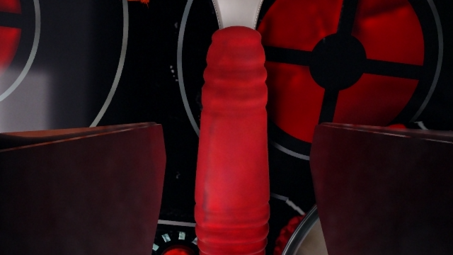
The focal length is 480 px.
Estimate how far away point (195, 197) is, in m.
0.139
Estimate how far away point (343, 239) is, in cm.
8.3
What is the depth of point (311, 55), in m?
0.138
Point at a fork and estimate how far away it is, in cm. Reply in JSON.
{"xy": [232, 59], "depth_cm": 12.6}
